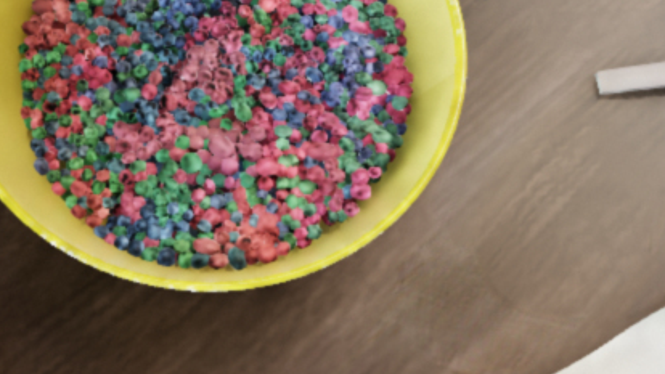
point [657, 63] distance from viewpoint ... 42.0 cm
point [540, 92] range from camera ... 41.6 cm
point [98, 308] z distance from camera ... 36.5 cm
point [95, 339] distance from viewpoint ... 36.1 cm
